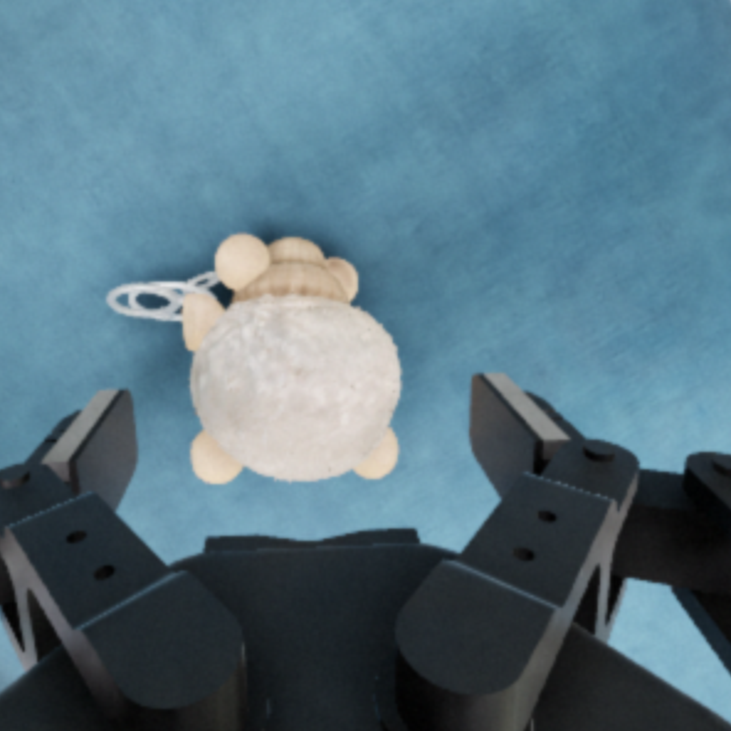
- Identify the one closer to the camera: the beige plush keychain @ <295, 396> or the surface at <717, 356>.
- the beige plush keychain @ <295, 396>
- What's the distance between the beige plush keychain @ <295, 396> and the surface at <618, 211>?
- 13.9 centimeters
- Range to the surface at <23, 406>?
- 20.2 centimeters
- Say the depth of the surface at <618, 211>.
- 20.8 centimeters
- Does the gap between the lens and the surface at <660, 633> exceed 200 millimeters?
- yes
